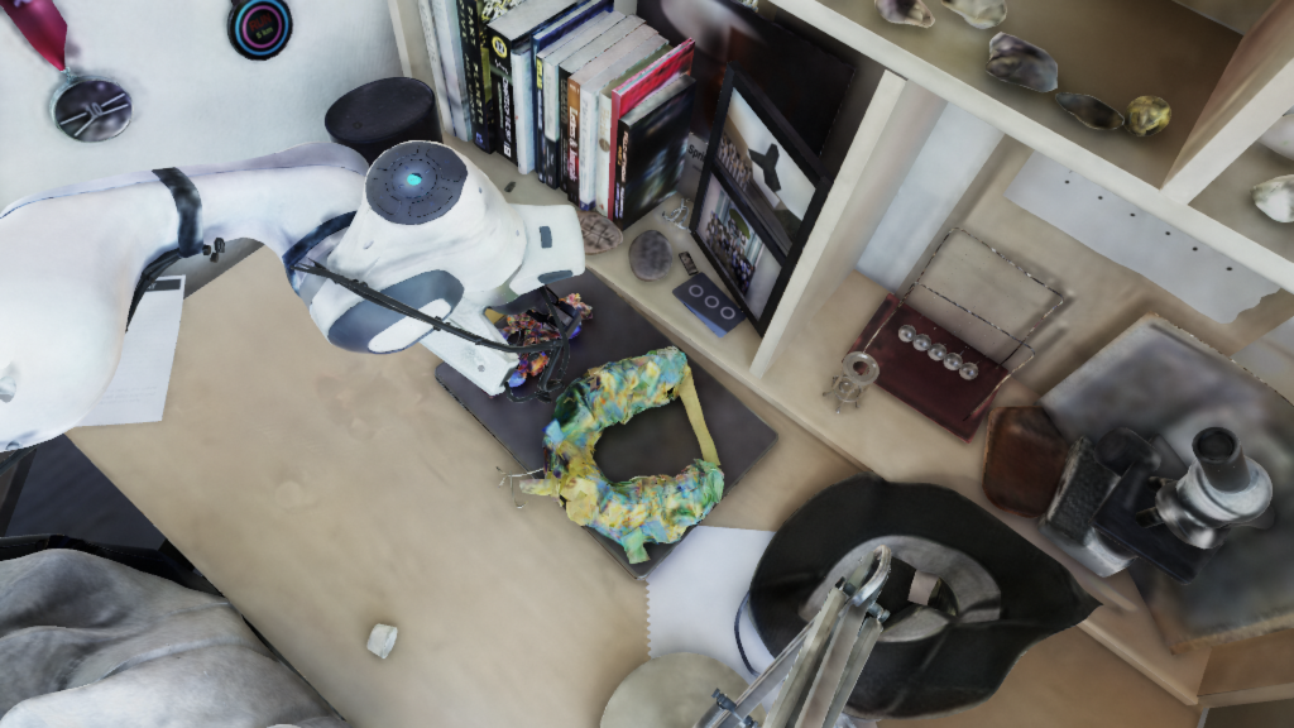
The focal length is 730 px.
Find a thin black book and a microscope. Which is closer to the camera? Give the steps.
Thin black book: pixel (662, 139), depth ≈ 93.0 cm
Microscope: pixel (1168, 531), depth ≈ 74.9 cm
Compare the depths: 74.9 < 93.0
Closer to the camera: microscope
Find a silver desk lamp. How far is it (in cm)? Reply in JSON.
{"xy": [830, 657], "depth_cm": 37.2}
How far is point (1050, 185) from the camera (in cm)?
75.4
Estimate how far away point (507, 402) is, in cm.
86.4
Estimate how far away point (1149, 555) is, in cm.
73.3
